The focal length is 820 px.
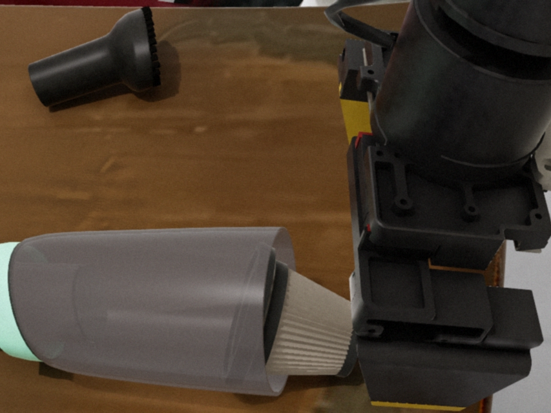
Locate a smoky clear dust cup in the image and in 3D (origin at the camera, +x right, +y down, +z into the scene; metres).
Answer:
(80, 286), at (-0.090, 0.037, 0.379)

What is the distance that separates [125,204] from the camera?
512mm

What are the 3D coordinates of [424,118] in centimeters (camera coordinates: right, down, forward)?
(4.7, -2.8, 25.5)

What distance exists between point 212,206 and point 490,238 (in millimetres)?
270

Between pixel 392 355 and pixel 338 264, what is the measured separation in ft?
0.645

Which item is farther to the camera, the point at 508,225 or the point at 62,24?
the point at 62,24

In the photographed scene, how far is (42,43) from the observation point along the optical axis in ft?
2.094

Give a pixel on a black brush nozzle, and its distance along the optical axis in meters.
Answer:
(125, 43), 0.552 meters

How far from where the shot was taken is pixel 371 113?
11.27 inches

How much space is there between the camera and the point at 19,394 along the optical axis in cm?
42.9

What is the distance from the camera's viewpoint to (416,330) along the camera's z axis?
0.269 m

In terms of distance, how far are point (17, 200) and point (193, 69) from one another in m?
0.158

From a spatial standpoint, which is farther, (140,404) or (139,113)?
(139,113)

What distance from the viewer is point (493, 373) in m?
0.271

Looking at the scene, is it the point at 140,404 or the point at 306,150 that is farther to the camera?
the point at 306,150

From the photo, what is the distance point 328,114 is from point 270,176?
0.217 ft

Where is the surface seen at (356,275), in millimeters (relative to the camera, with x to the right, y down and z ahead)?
(26, 22, 261)

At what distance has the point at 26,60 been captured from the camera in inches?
24.64

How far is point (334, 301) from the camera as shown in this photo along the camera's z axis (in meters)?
0.396
